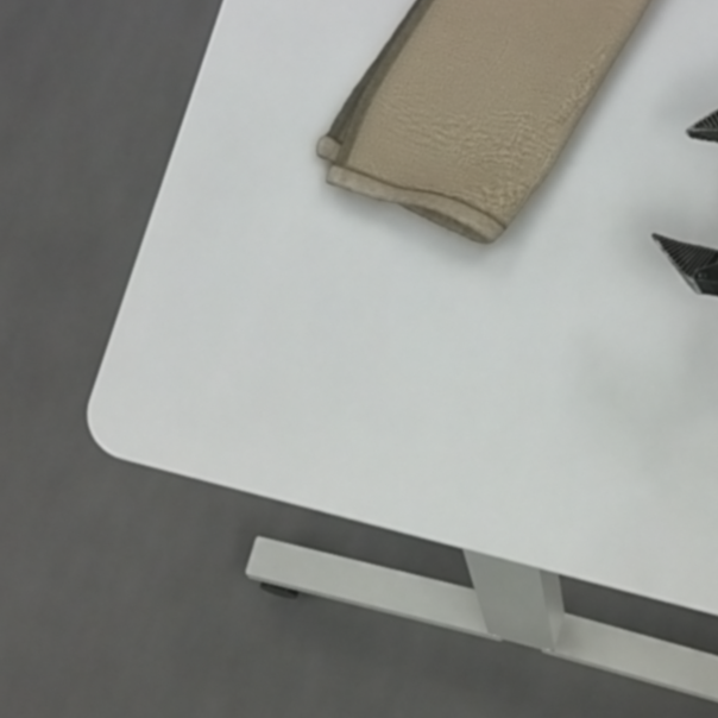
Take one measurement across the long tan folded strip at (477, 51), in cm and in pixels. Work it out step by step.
Physical size ≈ 16.7 cm
Endpoints: (411, 6), (580, 120)
Size in the image = √((580 − 411)² + (120 − 6)²) = 204 px
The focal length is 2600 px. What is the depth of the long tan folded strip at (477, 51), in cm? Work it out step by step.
Distance = focal length × physical size / size in the image = 2600 × 16.7 / 204 = 212.8 cm
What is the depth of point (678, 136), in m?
2.02
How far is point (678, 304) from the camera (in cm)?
197.9
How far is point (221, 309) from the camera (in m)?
2.00
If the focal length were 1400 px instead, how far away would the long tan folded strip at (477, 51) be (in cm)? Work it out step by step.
Distance = focal length × physical size / size in the image = 1400 × 16.7 / 204 = 114.6 cm
